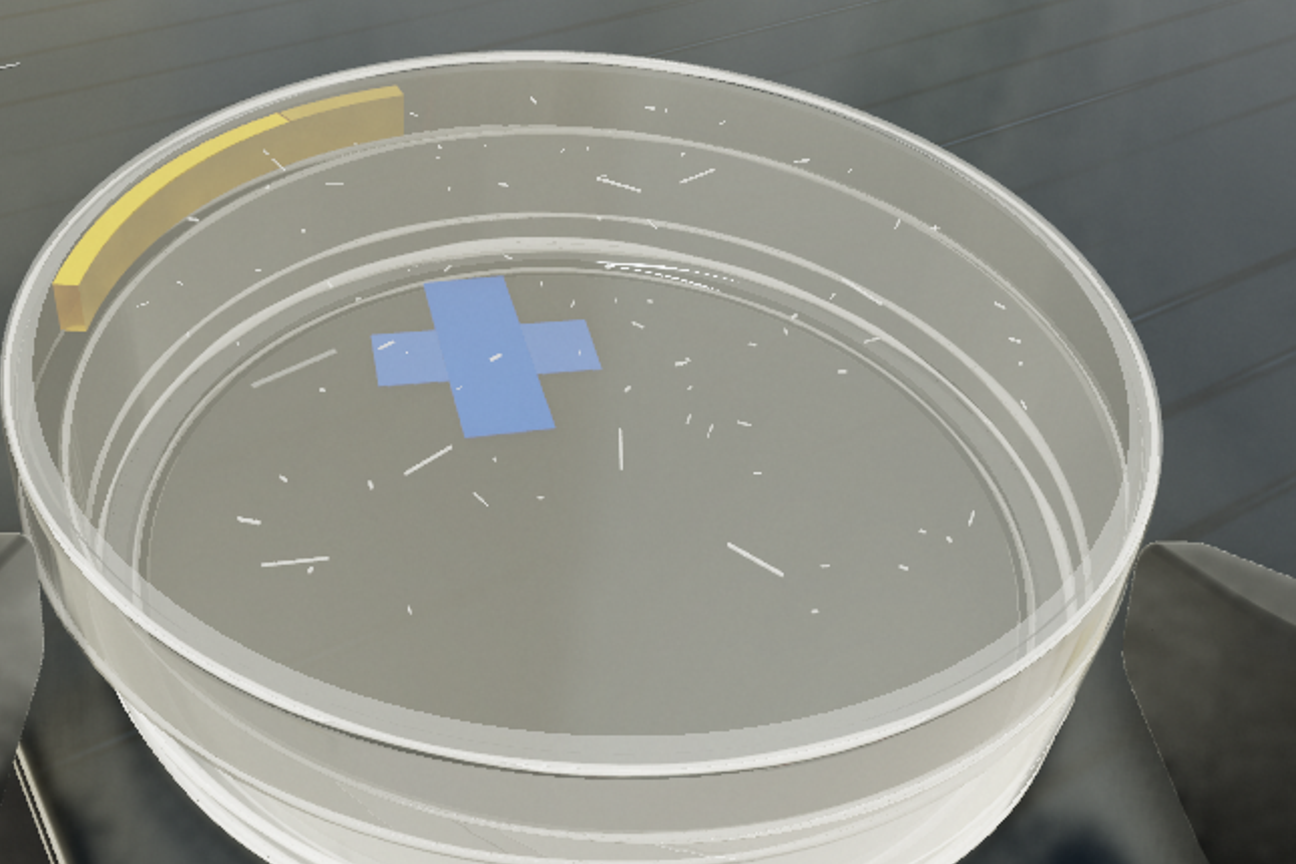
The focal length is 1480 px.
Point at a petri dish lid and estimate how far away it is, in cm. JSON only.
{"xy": [774, 459], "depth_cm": 10.9}
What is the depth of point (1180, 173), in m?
0.190
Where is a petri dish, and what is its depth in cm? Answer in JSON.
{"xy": [887, 842], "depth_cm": 9.6}
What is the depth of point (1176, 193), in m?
0.186
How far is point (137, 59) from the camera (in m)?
0.203
